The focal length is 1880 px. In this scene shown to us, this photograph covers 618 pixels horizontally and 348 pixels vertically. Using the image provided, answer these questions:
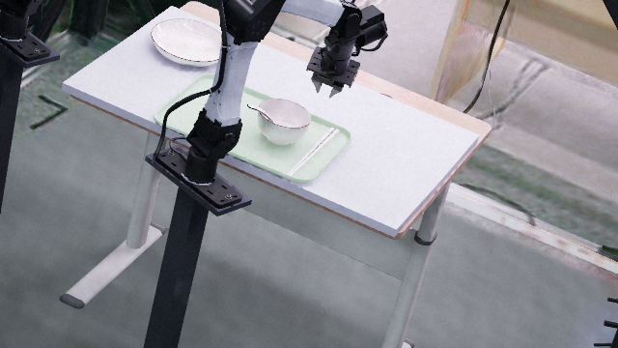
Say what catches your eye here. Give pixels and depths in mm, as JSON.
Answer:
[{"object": "cream bowl", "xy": [279, 111], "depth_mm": 4049}, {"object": "cream plate", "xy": [173, 43], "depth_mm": 4266}]

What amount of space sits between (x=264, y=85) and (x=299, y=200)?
14.53 inches

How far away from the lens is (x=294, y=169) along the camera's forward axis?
3.92 meters

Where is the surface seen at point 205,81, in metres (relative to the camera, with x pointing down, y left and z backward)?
(-0.205, 0.230, -4.162)

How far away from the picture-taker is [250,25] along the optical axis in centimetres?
357.9

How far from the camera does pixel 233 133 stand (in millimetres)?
3736

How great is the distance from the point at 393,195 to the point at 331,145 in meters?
0.20

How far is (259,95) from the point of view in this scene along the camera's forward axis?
4.15 meters

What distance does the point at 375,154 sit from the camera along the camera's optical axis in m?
4.07

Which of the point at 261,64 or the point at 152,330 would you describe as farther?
the point at 261,64

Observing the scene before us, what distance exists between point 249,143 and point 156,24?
0.46 m

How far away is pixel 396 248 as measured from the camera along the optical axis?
173.30 inches

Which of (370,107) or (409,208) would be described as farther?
(370,107)

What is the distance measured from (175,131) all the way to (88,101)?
0.21 m

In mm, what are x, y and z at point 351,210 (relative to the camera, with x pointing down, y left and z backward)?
(74, -88, -3856)

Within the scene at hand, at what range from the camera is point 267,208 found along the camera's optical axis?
450.9 centimetres

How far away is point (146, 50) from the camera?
13.874 ft
